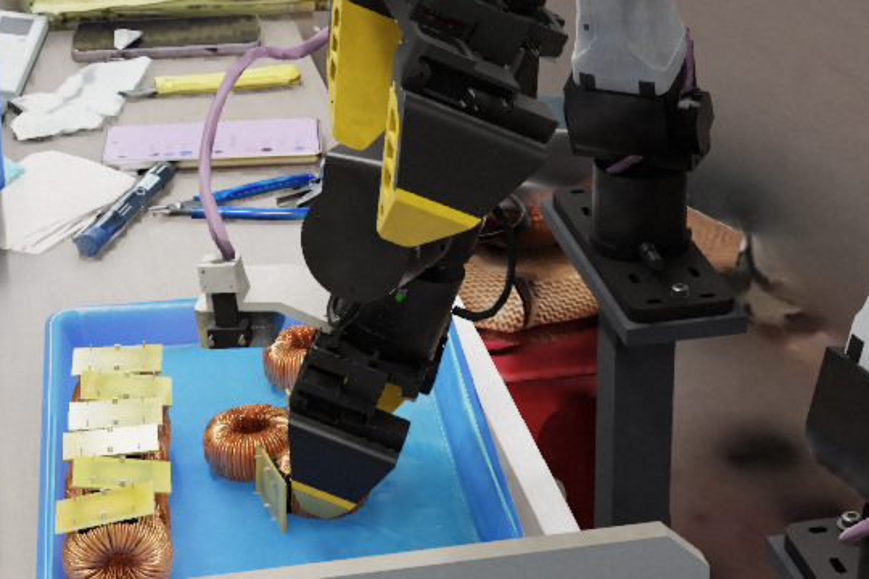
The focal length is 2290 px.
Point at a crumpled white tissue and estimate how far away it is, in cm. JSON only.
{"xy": [103, 103], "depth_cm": 180.8}
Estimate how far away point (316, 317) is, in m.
1.179
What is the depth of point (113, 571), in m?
1.156
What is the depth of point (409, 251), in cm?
107.5
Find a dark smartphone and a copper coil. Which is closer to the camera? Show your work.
Dark smartphone: at (156, 34), depth ≈ 193.9 cm
Copper coil: at (139, 544), depth ≈ 114.3 cm
Depths: 114.3 < 193.9
Closer to the camera: copper coil
